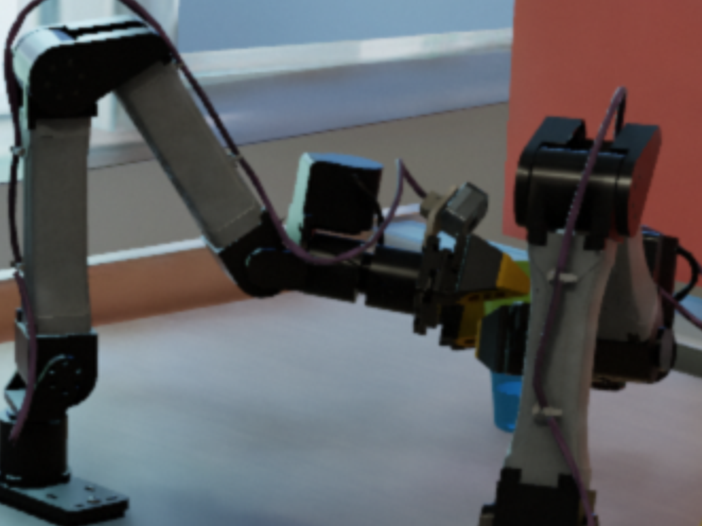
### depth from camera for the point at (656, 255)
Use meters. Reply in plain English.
3.09 metres.

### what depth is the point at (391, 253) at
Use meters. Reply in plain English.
Around 3.28 metres.

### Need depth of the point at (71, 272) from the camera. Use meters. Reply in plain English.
Around 3.21 metres.

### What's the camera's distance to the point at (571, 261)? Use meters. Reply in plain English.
It's 2.81 metres away.

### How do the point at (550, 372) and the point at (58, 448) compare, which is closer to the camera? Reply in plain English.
Looks like the point at (550, 372).

